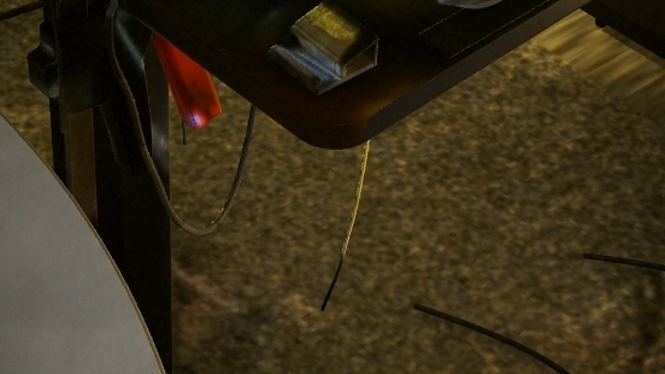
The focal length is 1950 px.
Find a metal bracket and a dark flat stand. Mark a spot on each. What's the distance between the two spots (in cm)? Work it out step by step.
Metal bracket: pixel (330, 63), depth ≈ 103.5 cm
Dark flat stand: pixel (507, 10), depth ≈ 108.4 cm
Gap across the image ≈ 10.5 cm
Depth gap = 108.4 - 103.5 = 4.9 cm
Straight-line distance = √(gap across the image² + depth gap²) = √(10.5² + 4.9²) = 11.6 cm
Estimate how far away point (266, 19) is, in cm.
107.9
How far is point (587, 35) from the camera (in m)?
2.383
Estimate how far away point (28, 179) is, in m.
1.095
